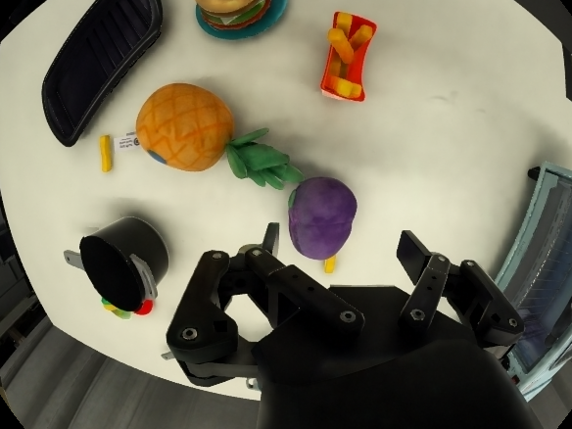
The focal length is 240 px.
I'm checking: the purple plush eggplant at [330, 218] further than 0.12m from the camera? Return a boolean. True
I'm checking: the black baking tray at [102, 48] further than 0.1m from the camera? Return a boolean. True
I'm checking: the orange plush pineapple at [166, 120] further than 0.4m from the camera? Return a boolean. False
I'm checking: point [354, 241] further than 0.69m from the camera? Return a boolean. False
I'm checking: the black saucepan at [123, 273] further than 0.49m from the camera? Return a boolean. False
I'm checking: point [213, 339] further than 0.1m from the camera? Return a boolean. False
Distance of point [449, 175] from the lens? About 0.246m.
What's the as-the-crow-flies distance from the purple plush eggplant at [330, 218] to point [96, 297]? About 0.510m.
